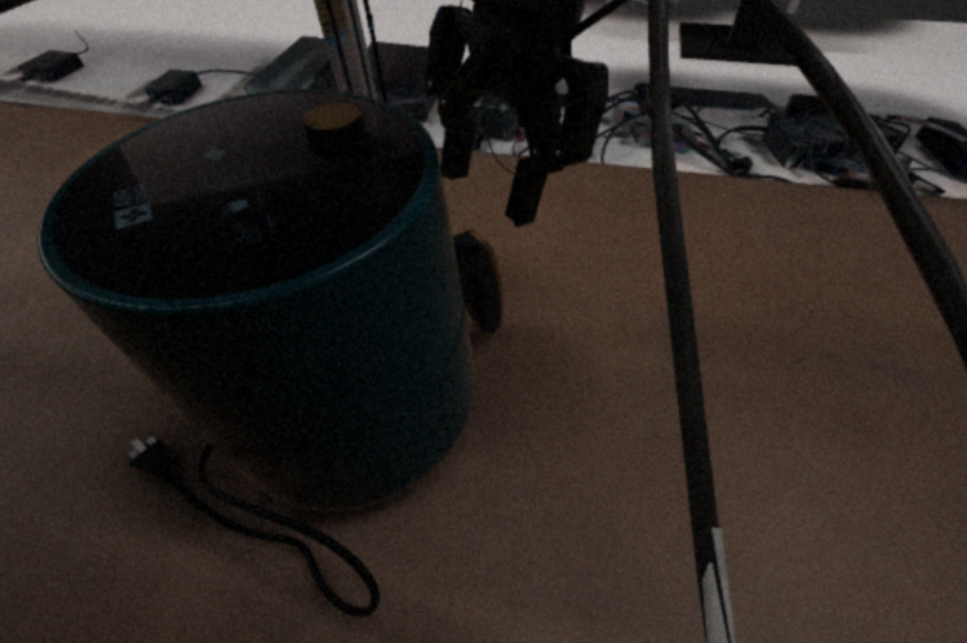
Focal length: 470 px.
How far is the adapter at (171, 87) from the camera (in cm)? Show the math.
Real span ≈ 8.9 cm
Edge pixels: (157, 98), (195, 72)
Span in pixels = √((195 - 157)² + (98 - 72)²) = 46 px
Depth = focal length × real span / span in pixels = 470 × 8.9 / 46 = 90.9 cm
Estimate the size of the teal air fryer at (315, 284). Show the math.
Real span ≈ 29.8 cm
Edge pixels: (156, 120), (460, 433)
Span in pixels = √((460 - 156)² + (433 - 120)²) = 436 px
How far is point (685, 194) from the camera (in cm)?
67.1
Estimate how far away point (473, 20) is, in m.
0.314
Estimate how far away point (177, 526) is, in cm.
39.1
